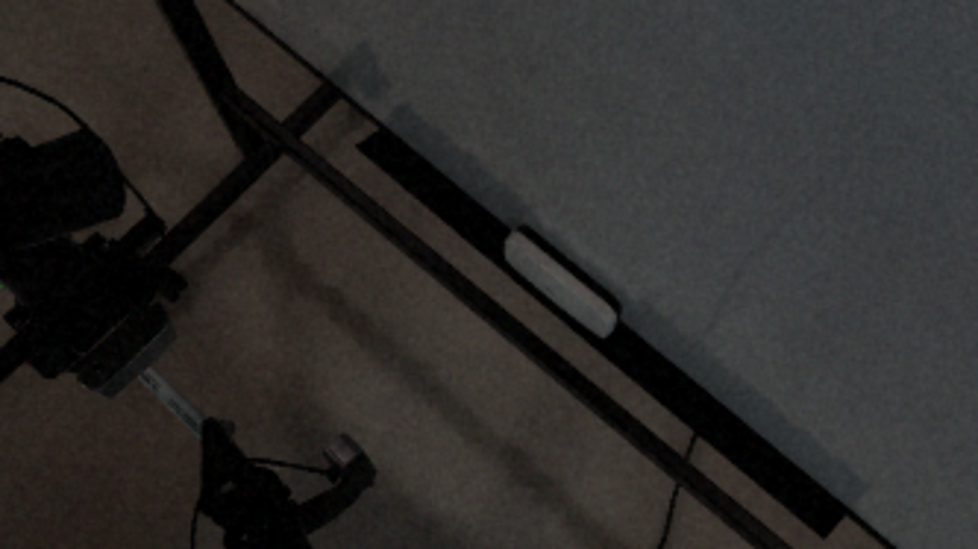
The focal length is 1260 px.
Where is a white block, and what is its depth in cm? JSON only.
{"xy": [597, 315], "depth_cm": 117.3}
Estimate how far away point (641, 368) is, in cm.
121.1
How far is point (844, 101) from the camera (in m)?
0.635
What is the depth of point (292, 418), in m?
1.928
